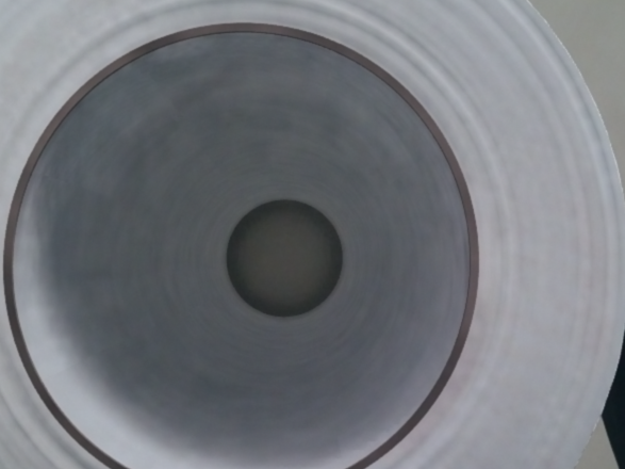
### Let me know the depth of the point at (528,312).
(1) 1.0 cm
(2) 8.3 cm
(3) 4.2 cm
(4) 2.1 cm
(2)

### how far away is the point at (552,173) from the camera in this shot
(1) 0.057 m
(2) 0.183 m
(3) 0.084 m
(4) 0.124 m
(3)

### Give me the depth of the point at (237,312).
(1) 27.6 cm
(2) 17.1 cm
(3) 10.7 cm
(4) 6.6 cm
(1)

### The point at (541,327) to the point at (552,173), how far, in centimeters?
1.6 cm

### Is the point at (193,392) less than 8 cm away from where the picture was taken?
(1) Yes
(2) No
(2)

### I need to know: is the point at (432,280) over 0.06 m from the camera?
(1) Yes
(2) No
(1)

